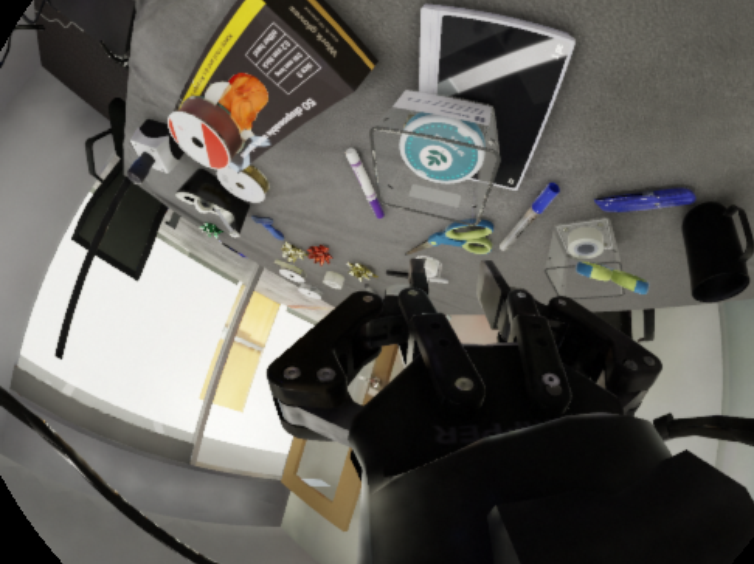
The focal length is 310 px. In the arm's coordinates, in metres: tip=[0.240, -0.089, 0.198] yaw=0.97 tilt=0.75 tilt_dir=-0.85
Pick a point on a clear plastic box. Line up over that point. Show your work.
Clear plastic box: at (450, 121)
Spot straight below the gripper: (480, 110)
Offset right in the image ≈ -0.022 m
Offset up in the image ≈ 0.006 m (as if seen from straight overhead; perspective puts the point's pixel below the landing spot)
Image right, in the arm's axes = (cos(yaw), sin(yaw)) = (cos(0.97), sin(0.97)) = (0.565, 0.825)
Image up, in the arm's axes = (-sin(yaw), cos(yaw)) = (-0.825, 0.565)
Move = offset right × image right + offset up × image up = -0.022 × (0.565, 0.825) + 0.006 × (-0.825, 0.565) = (-0.017, -0.015) m
Target = tip + move = (0.240, -0.089) + (-0.017, -0.015) = (0.223, -0.104) m
Length of the move = √((-0.017)² + (-0.015)²) = 0.023 m
Lined up to begin with (within 0.02 m)? 0.023 ≥ 0.02, so no
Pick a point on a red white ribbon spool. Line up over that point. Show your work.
Red white ribbon spool: at (216, 126)
Spot straight below the gripper: (480, 110)
Offset right in the image ≈ -0.256 m
Offset up in the image ≈ -0.026 m
Image right, in the arm's axes = (cos(yaw), sin(yaw)) = (cos(0.97), sin(0.97)) = (0.565, 0.825)
Image up, in the arm's axes = (-sin(yaw), cos(yaw)) = (-0.825, 0.565)
Move = offset right × image right + offset up × image up = -0.256 × (0.565, 0.825) + (-0.026) × (-0.825, 0.565) = (-0.123, -0.226) m
Target = tip + move = (0.240, -0.089) + (-0.123, -0.226) = (0.117, -0.315) m
Length of the move = √((-0.123)² + (-0.226)²) = 0.257 m
Lined up to begin with (within 0.02 m)? 0.257 ≥ 0.02, so no
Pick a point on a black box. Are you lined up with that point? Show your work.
Black box: at (297, 72)
Spot straight below the gripper: (480, 110)
Offset right in the image ≈ -0.155 m
Offset up in the image ≈ 0.027 m
Image right, in the arm's axes = (cos(yaw), sin(yaw)) = (cos(0.97), sin(0.97)) = (0.565, 0.825)
Image up, in the arm's axes = (-sin(yaw), cos(yaw)) = (-0.825, 0.565)
Move = offset right × image right + offset up × image up = -0.155 × (0.565, 0.825) + 0.027 × (-0.825, 0.565) = (-0.110, -0.113) m
Target = tip + move = (0.240, -0.089) + (-0.110, -0.113) = (0.130, -0.202) m
Length of the move = √((-0.110)² + (-0.113)²) = 0.158 m
Lined up (within 0.02 m)? 0.158 ≥ 0.02, so no
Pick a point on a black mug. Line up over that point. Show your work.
Black mug: at (711, 239)
Spot straight below the gripper: (480, 110)
Offset right in the image ≈ 0.296 m
Offset up in the image ≈ -0.016 m
Image right, in the arm's axes = (cos(yaw), sin(yaw)) = (cos(0.97), sin(0.97)) = (0.565, 0.825)
Image up, in the arm's axes = (-sin(yaw), cos(yaw)) = (-0.825, 0.565)
Move = offset right × image right + offset up × image up = 0.296 × (0.565, 0.825) + (-0.016) × (-0.825, 0.565) = (0.180, 0.235) m
Target = tip + move = (0.240, -0.089) + (0.180, 0.235) = (0.420, 0.146) m
Length of the move = √(0.180² + 0.235²) = 0.296 m
Lined up to begin with (within 0.02 m)? 0.296 ≥ 0.02, so no
